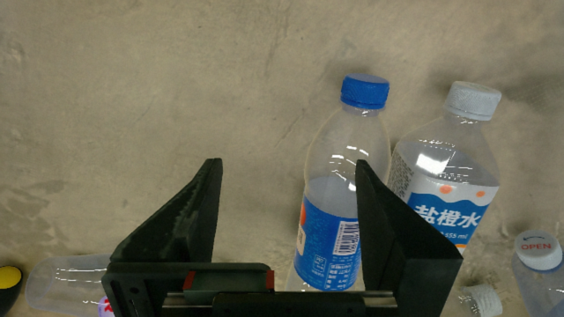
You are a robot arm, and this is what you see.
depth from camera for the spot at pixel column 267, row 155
It's roughly 269 millimetres from the lens.
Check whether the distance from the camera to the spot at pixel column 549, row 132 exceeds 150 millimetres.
yes
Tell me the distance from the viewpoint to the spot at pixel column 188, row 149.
266 millimetres from the camera.
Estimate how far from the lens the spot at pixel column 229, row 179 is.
It's roughly 279 millimetres from the lens.
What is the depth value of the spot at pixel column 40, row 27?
Approximately 222 millimetres.
